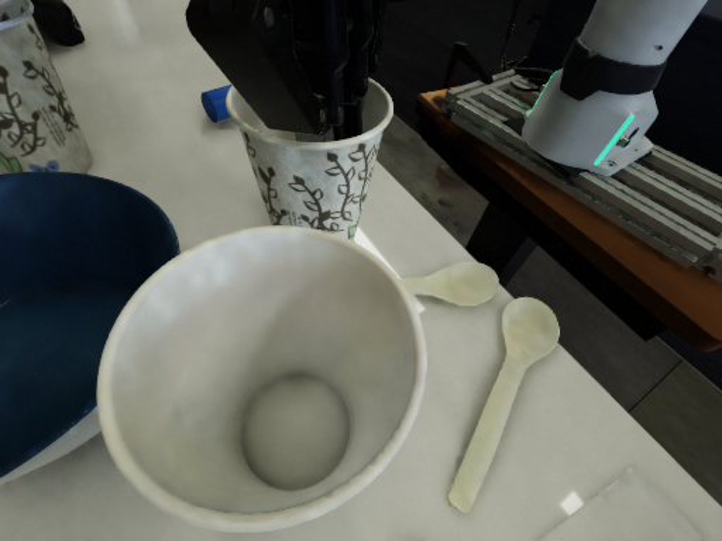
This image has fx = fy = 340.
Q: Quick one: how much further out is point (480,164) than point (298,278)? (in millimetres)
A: 484 mm.
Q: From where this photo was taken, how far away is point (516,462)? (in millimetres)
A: 189 mm.
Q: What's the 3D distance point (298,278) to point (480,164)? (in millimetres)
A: 577 mm.
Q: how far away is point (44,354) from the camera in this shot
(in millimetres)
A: 199 mm.
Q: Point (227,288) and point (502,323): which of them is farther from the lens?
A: Point (502,323).
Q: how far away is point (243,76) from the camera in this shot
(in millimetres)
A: 126 mm.
